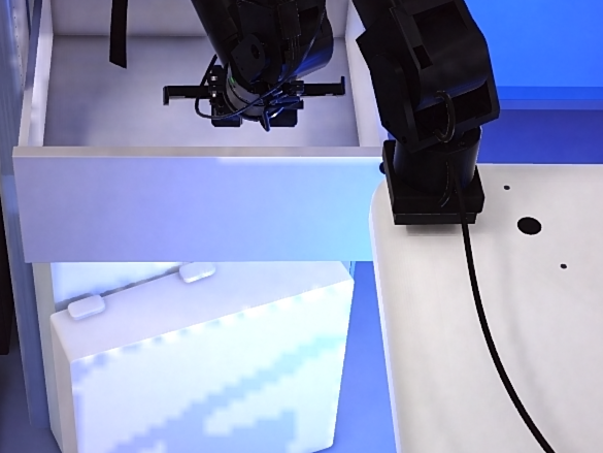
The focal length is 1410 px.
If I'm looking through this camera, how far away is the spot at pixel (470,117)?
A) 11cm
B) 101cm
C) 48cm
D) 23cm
B) 101cm
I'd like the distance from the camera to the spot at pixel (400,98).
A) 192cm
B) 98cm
B) 98cm
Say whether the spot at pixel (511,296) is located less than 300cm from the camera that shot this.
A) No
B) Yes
B) Yes
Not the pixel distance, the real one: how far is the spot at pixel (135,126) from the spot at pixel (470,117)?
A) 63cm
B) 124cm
A) 63cm
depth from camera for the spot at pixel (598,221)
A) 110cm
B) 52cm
A) 110cm
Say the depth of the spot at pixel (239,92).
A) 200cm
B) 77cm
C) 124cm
C) 124cm
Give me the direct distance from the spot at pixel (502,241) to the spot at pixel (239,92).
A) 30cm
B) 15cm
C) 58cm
A) 30cm
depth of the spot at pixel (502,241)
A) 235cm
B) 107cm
B) 107cm
